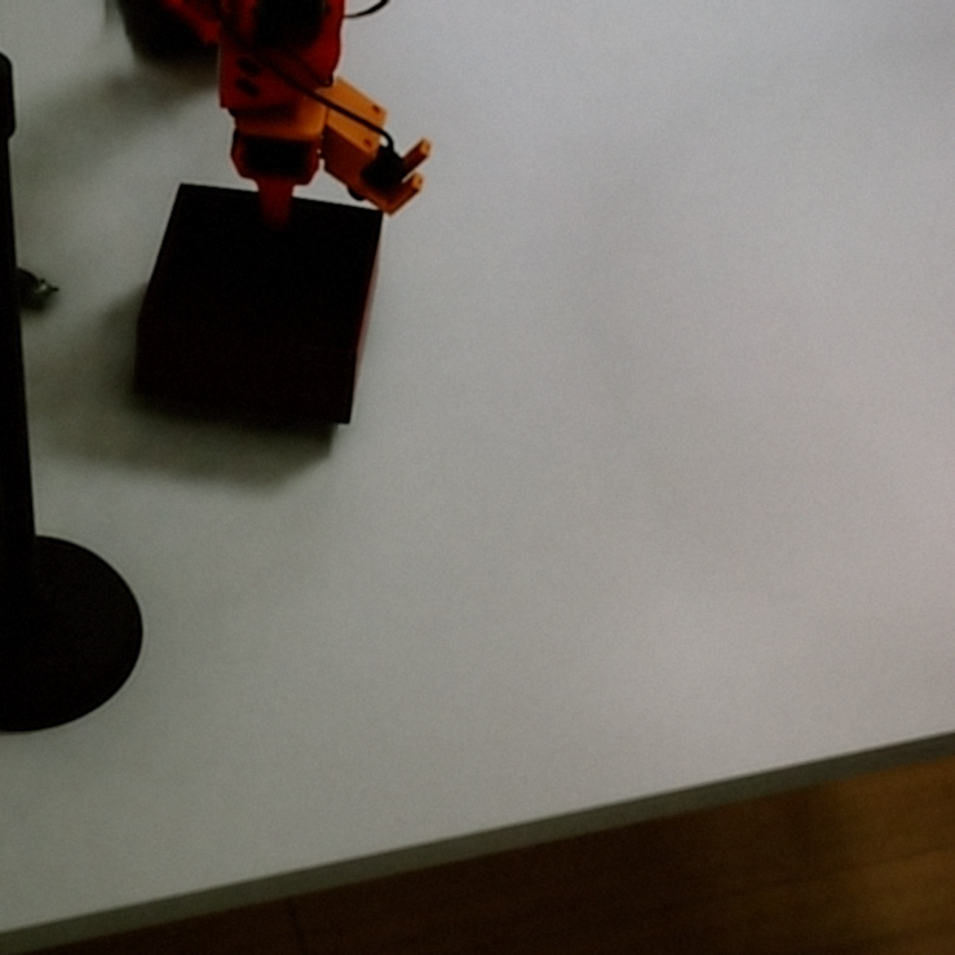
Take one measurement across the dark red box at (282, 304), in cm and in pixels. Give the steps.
True span ≈ 12.3 cm
Edge pixels: (148, 284), (369, 317)
Span in pixels = √((369 − 148)² + (317 − 284)²) = 223 px
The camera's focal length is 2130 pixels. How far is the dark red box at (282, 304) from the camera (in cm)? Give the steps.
Depth = focal length × true span ÷ span in pixels = 2130 × 12.3 ÷ 223 = 117.5 cm
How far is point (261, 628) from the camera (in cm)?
109.4
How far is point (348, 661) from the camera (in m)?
1.08
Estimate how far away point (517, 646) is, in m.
1.09
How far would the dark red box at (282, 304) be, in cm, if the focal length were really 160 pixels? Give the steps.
Depth = focal length × true span ÷ span in pixels = 160 × 12.3 ÷ 223 = 8.8 cm
